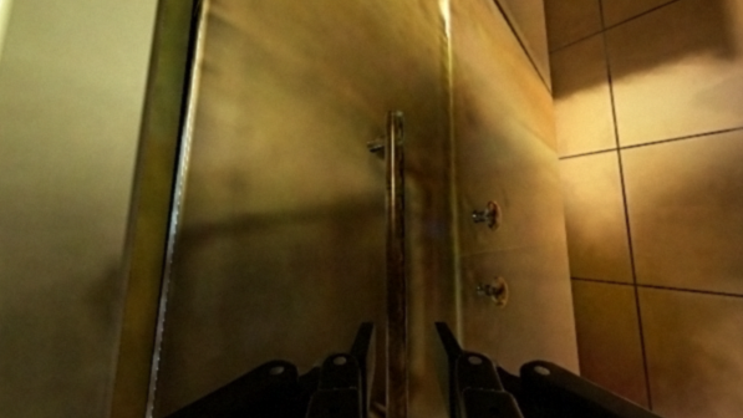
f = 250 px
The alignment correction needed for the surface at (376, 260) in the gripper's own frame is 0.016 m left and 0.036 m up.
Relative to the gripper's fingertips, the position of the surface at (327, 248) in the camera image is higher.
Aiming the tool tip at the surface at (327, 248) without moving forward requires 0.041 m left and 0.045 m up.
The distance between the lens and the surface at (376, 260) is 0.164 m.
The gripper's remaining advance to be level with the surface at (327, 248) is 0.008 m.
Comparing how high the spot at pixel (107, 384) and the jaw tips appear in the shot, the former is lower.
